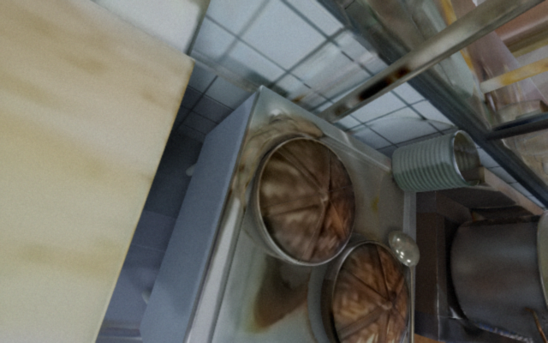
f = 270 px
As the crow flies, the beige rag near (x=312, y=131) to the green tin can near (x=430, y=159) is 350 millimeters.
As the crow flies, the surface at (x=344, y=264) to the large steel ladle near (x=407, y=254) is 230 millimeters.
The distance from the camera to the green tin can near (x=430, y=159) is 741 millimeters.
Relative to the camera, the surface at (x=388, y=340) sits at a depth of 633 millimeters.
The distance between the camera and the beige rag near (x=312, y=131) comes out to 673 millimeters.
Of the surface at (x=419, y=229) and the surface at (x=503, y=239), the one in front from the camera's view is the surface at (x=503, y=239).
The large steel ladle near (x=407, y=254) sits 738 millimeters from the camera.
From where the picture was taken, the surface at (x=340, y=15) is about 528 millimeters away.
